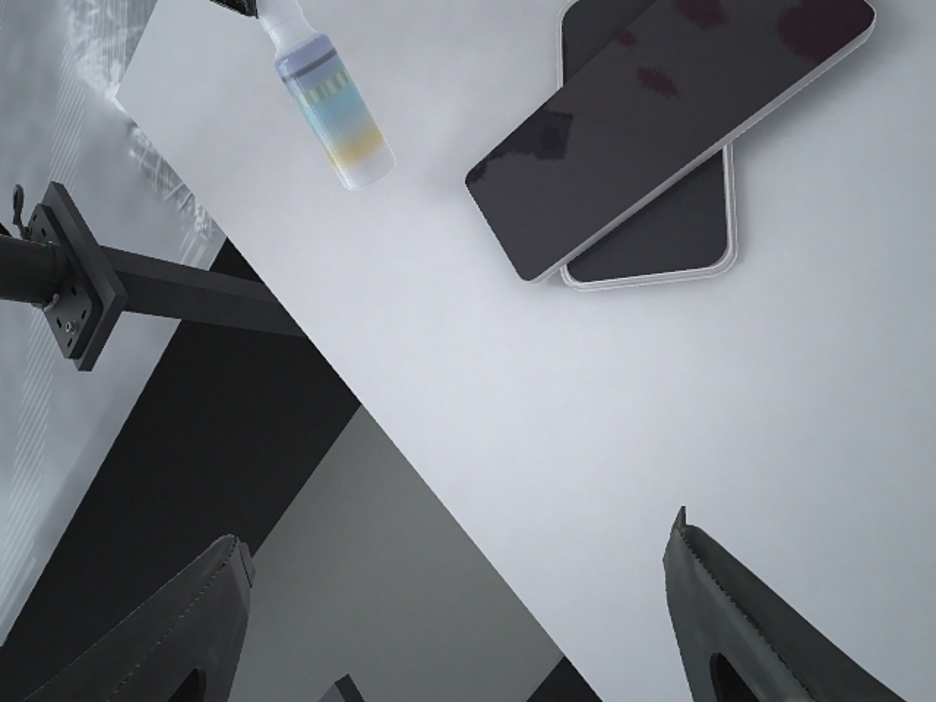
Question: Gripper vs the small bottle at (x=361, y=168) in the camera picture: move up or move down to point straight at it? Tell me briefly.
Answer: Up from the camera's view.

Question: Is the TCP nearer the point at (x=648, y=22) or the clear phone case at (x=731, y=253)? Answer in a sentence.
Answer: I'd say the clear phone case at (x=731, y=253).

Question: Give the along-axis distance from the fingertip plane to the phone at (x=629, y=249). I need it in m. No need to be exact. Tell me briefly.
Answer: Roughly 0.16 m.

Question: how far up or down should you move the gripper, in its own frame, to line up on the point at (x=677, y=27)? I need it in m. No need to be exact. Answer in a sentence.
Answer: The point at (x=677, y=27) is 0.09 m up.

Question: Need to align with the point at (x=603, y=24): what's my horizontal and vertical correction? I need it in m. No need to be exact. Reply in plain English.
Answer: 0.07 m right and 0.09 m up to line up with the point at (x=603, y=24).

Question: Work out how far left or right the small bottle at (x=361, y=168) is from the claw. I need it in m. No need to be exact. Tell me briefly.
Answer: About 0.05 m left.

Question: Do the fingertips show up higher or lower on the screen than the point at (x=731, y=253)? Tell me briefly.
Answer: The fingertips are lower in the photo.

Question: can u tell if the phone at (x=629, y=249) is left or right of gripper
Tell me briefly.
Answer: Confirmed: right.

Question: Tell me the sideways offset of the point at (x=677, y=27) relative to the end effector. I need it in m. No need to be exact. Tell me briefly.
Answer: 0.09 m right.

